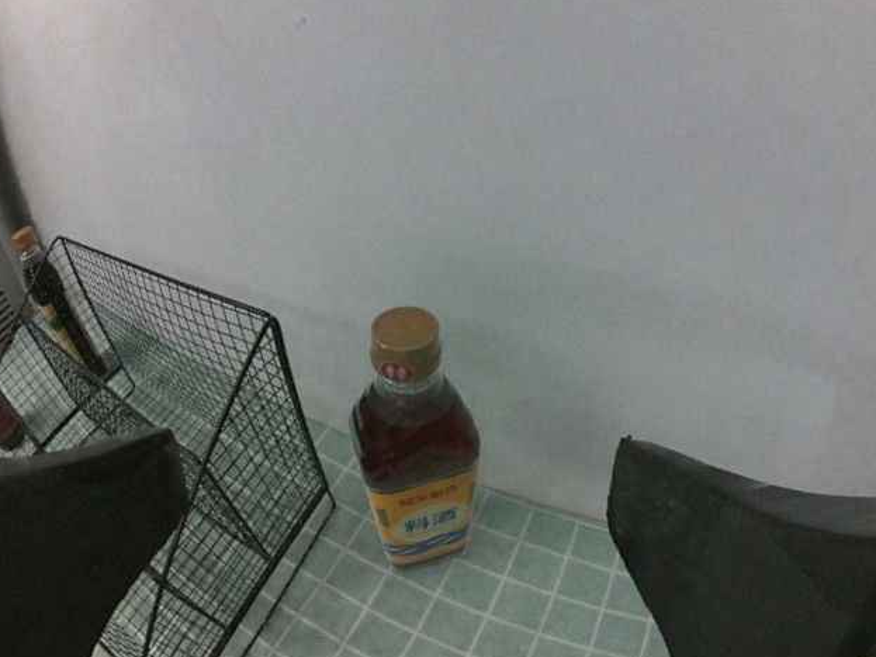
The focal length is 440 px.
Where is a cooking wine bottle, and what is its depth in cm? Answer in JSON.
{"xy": [411, 469], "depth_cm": 22.4}
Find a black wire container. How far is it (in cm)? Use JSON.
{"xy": [197, 463], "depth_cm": 20.5}
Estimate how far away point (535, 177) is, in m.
0.22
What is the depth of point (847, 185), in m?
0.14
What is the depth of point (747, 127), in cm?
15.7
